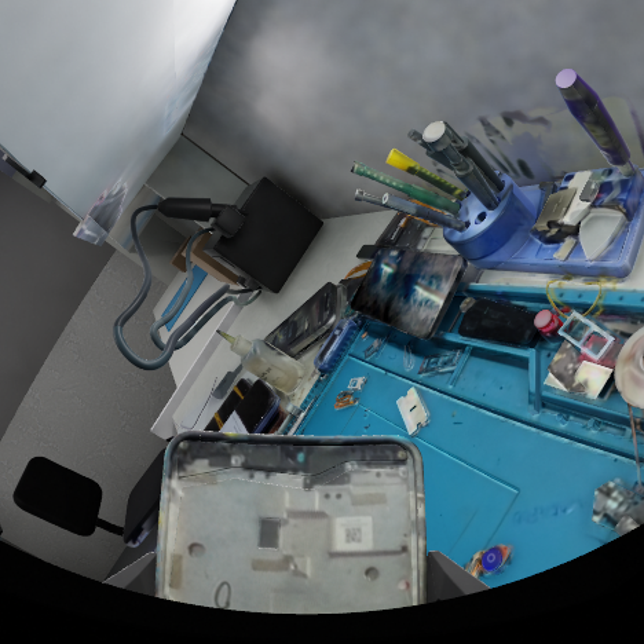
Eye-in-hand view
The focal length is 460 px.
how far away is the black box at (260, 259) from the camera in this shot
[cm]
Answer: 71.5 cm.
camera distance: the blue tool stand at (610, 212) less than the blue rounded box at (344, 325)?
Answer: Yes.
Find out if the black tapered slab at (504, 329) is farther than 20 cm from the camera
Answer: Yes.
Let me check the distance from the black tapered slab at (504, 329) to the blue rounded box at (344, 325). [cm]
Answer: 21.0 cm.
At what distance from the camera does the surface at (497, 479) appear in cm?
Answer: 24.7 cm.
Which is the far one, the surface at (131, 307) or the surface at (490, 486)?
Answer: The surface at (131, 307).
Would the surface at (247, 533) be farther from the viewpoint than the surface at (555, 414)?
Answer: No.
